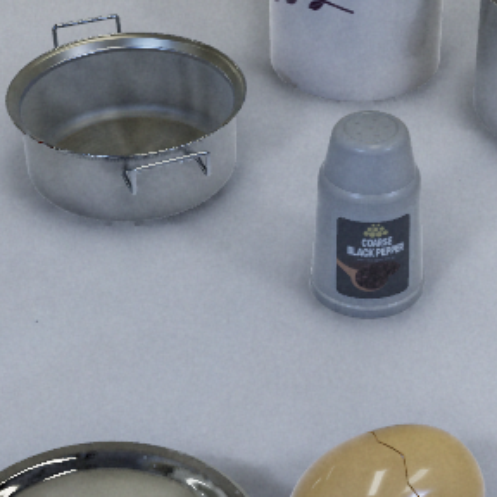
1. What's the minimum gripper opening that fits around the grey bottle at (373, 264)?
Approx. 1.5in.
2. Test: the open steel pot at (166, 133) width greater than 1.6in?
Yes.
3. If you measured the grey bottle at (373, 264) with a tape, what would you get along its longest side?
Approx. 3.1in.
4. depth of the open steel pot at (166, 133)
Approx. 25.4in.
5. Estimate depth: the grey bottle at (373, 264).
Approx. 20.8in.
